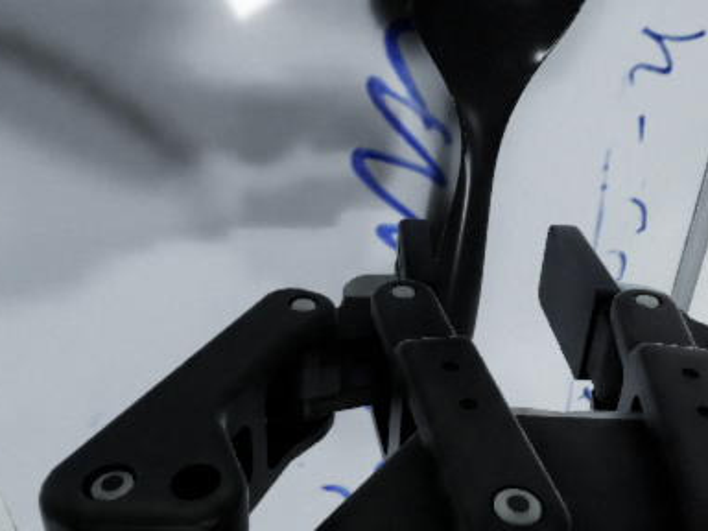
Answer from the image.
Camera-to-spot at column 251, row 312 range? 0.115 m
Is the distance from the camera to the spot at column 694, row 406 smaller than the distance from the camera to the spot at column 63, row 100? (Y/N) Y
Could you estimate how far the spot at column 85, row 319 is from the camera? 0.179 m
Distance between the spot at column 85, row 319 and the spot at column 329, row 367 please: 0.089 m
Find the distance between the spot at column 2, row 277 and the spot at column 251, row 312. 0.084 m
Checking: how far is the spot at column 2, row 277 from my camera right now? 0.165 m
